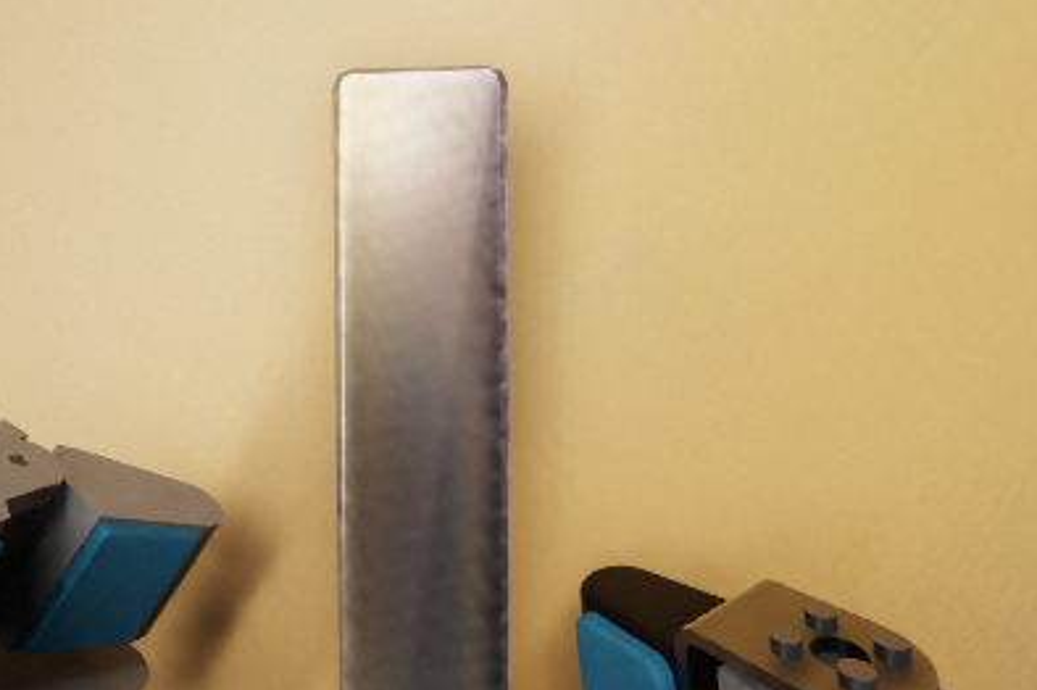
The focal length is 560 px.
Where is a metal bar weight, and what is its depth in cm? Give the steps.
Pixel: (406, 122)
Edge pixels: (337, 413), (507, 411)
Size in the image = √((507 - 337)² + (413 - 411)²) = 170 px
True size ≈ 3.3 cm
Distance from the camera = focal length · true size / size in the image = 560 · 3.3 / 170 = 10.9 cm
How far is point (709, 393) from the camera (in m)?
0.132
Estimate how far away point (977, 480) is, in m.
0.129
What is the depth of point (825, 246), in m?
0.130
